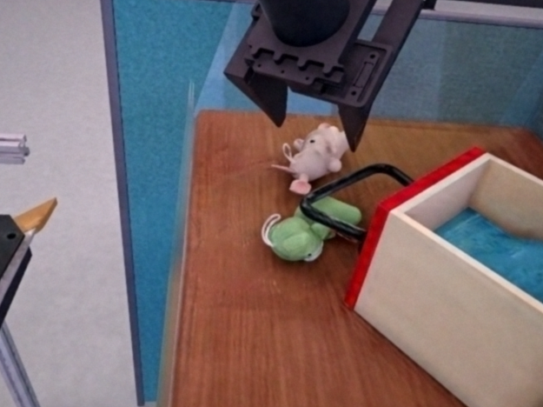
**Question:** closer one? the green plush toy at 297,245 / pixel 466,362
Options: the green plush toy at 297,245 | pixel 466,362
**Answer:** pixel 466,362

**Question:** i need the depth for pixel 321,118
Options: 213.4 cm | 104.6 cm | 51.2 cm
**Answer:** 51.2 cm

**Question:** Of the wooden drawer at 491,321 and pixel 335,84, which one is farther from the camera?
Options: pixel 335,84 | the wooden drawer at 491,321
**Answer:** pixel 335,84

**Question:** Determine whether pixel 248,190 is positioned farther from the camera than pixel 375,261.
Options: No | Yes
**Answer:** Yes

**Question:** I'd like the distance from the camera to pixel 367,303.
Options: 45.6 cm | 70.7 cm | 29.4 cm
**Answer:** 29.4 cm

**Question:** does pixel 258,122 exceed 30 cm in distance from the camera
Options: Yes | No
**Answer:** Yes

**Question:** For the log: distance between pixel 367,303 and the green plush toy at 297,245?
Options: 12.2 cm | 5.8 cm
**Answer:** 5.8 cm

